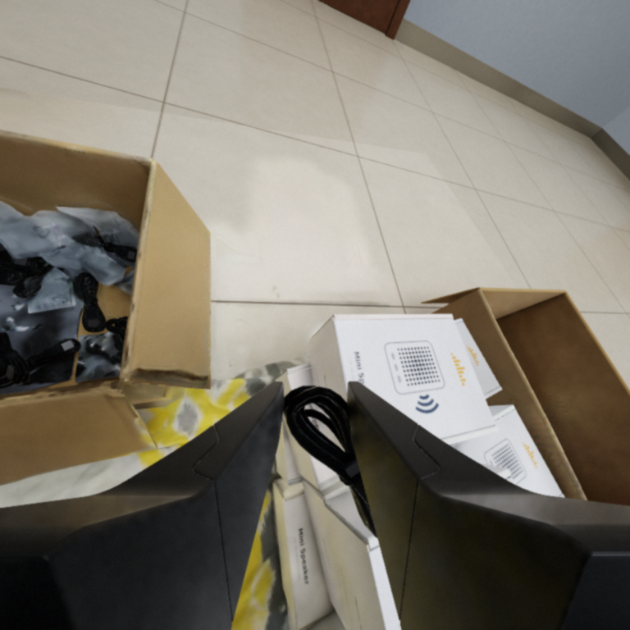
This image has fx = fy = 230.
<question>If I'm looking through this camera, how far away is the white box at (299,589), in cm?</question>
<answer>26.2 centimeters</answer>
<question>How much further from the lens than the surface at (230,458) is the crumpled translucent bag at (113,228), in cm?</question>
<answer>33.9 centimeters</answer>
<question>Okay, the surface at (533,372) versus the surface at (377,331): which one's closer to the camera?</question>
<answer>the surface at (377,331)</answer>
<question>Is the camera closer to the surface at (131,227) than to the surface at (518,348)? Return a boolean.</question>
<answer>true</answer>
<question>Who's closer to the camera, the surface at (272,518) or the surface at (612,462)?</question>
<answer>the surface at (272,518)</answer>
